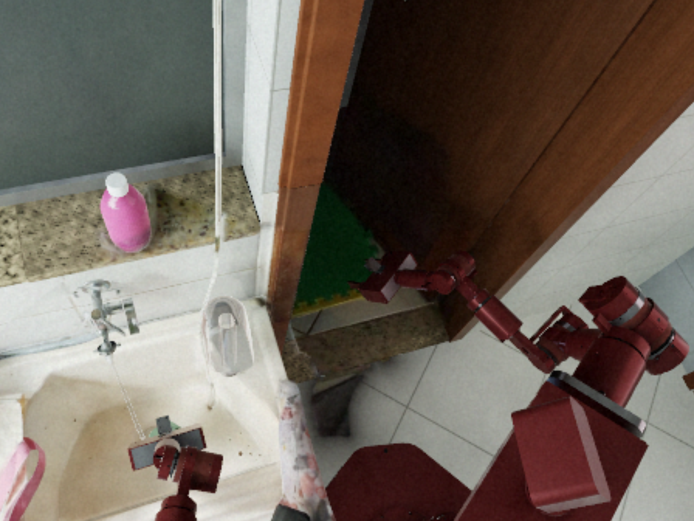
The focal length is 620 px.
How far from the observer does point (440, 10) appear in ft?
5.320

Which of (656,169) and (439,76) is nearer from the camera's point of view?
(656,169)

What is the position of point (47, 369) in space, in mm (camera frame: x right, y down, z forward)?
(-606, 221, 1252)

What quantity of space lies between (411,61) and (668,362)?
1.118 metres

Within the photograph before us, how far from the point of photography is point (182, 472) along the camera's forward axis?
102.4 centimetres

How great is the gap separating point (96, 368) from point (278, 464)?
43.8 cm

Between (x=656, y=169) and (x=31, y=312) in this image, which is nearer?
(x=31, y=312)

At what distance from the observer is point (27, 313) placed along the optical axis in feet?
3.663

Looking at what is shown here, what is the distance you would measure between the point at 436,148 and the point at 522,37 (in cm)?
51.4

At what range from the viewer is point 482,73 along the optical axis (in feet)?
5.269

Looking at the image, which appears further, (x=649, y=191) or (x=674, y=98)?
(x=649, y=191)

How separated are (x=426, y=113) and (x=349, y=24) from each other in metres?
1.181

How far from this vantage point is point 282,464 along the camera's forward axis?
4.194 feet

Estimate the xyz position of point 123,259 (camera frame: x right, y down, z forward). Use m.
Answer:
(-0.368, -0.001, 1.024)

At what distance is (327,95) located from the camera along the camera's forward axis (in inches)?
32.66

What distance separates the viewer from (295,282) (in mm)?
1348

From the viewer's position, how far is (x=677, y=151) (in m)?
1.441
